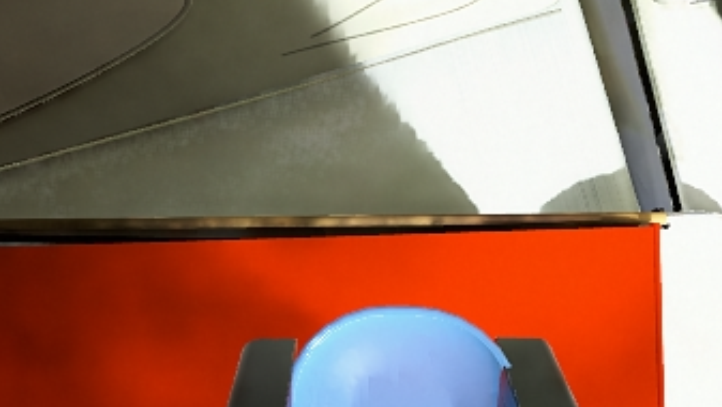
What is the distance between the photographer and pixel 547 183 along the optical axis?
1.505ft

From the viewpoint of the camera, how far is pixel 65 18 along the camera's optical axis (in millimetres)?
393

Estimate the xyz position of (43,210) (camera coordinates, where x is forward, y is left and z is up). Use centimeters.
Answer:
(45.7, 12.7, -0.3)

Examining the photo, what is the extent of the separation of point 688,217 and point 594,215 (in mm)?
261

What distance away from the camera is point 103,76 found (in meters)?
0.427

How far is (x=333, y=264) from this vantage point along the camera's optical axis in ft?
0.609

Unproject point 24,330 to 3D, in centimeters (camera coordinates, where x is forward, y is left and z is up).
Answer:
(18.7, 5.5, -2.1)

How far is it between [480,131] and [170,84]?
0.410 feet

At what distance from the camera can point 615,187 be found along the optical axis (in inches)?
18.11

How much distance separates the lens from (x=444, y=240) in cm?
18.5

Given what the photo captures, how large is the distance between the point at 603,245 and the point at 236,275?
6.0cm

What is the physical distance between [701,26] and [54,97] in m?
0.257

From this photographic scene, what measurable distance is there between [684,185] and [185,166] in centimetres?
20.0

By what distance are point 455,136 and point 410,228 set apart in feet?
0.889

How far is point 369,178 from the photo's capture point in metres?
0.458

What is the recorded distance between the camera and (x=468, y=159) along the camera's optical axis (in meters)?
0.458

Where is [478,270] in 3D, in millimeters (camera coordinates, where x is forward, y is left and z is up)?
(185, -19, -11)

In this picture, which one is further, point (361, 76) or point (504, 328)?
point (361, 76)

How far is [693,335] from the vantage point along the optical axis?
0.433m

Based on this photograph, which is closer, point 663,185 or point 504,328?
point 504,328
